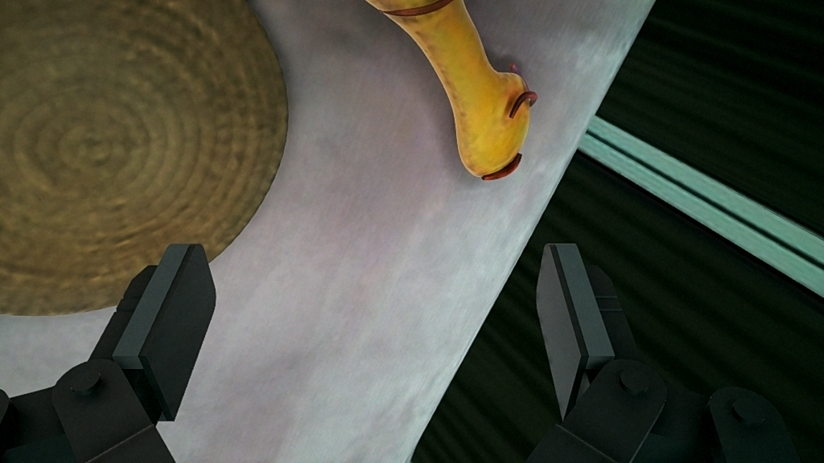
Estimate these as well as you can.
The spot at 245,342 and the yellow rubber chicken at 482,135, which one is more close to the robot fingers? Closer one's the yellow rubber chicken.
Determine whether the spot at 2,370 or the spot at 583,79 is closer to the gripper's fingertip. The spot at 2,370.
